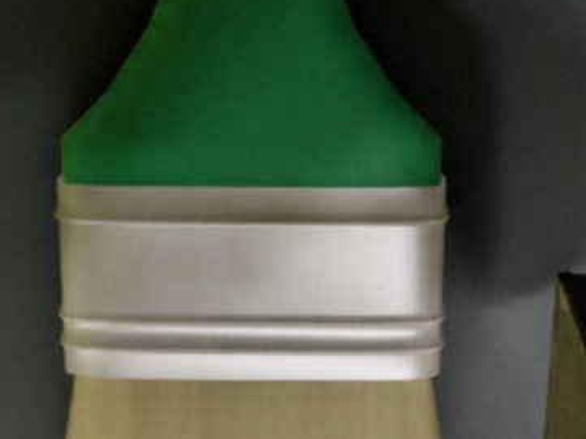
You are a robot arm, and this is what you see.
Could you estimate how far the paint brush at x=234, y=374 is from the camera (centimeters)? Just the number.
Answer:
18.1
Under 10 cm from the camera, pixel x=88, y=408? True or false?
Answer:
false
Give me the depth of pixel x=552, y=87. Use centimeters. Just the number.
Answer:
18.4
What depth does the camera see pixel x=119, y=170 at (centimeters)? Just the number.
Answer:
17.5
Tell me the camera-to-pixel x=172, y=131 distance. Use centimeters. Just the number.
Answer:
17.4
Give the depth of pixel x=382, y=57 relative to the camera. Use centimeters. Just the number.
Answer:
18.3
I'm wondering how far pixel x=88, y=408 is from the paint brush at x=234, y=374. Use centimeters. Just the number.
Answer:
2.1
